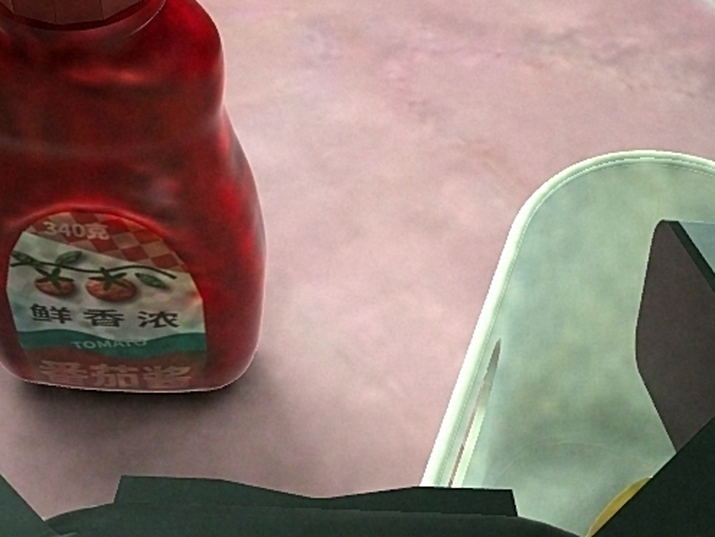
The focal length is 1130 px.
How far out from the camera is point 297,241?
14.71 inches

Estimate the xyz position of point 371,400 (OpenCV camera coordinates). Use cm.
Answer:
(0.4, 3.9, 33.8)

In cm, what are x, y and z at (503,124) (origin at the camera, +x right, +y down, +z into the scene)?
(5.4, -5.3, 41.6)

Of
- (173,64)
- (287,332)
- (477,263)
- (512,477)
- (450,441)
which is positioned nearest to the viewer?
(450,441)

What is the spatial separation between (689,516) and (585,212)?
7.32 inches

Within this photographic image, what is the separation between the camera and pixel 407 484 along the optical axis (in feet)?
1.056

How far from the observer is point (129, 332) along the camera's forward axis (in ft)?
0.979

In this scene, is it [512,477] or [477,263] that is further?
[477,263]

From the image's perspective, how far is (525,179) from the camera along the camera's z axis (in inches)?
15.71

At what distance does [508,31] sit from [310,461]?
0.208 m

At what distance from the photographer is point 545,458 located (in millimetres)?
326

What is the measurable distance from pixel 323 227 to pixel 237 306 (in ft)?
0.291

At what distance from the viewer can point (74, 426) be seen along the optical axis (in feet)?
1.068

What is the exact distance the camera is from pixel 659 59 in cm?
44.5

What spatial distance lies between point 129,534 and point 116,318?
8.51 inches

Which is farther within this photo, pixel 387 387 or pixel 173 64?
pixel 387 387

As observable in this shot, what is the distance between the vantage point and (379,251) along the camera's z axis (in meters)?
0.374

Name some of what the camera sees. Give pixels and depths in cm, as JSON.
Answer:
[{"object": "red ketchup bottle", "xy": [91, 28], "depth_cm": 21.9}]
